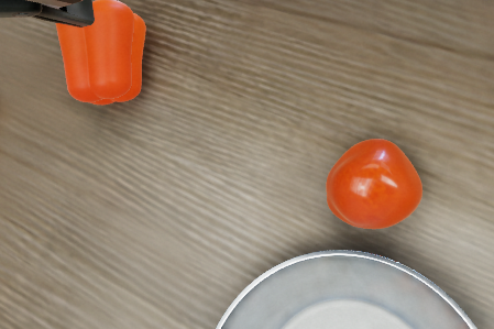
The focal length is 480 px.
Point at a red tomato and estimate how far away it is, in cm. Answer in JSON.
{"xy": [355, 190], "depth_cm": 21.1}
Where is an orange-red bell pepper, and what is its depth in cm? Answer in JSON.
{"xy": [97, 70], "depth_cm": 26.5}
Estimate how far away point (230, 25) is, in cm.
29.3
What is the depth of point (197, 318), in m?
0.256
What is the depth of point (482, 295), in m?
0.225
